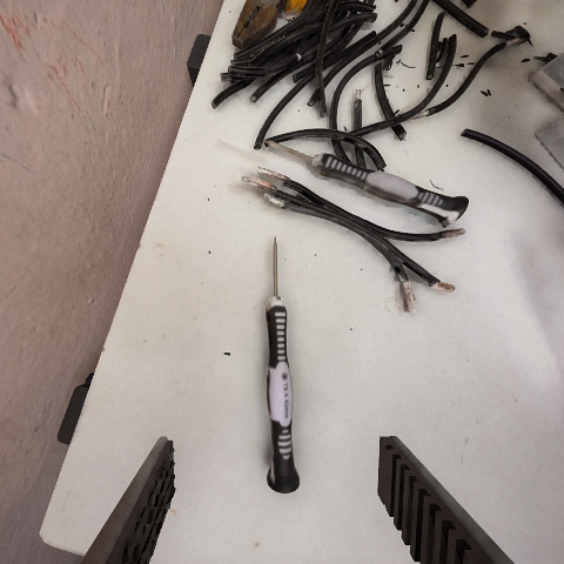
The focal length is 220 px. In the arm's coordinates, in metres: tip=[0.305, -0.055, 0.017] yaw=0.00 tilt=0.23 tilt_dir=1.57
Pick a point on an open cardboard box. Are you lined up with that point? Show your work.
Open cardboard box: at (552, 72)
Where the gripper would land: (271, 420)
Gap right in the picture: about 0.217 m
Gap up in the picture: about 0.242 m
Picture right, in the arm's axes = (cos(yaw), sin(yaw)) = (cos(0.00), sin(0.00)) = (1.000, 0.000)
Picture up, in the arm's axes = (-sin(yaw), cos(yaw)) = (0.000, 1.000)
Move = gap right * picture right + gap up * picture up = 0.217 * (1.000, 0.000) + 0.242 * (0.000, 1.000) = (0.217, 0.242) m
Target = tip + move = (0.305, -0.055) + (0.217, 0.242) = (0.522, 0.187) m
Distance to move = sqrt(0.217^2 + 0.242^2) = 0.325 m
Lined up (within 0.02 m)? 0.325 >= 0.02, so no
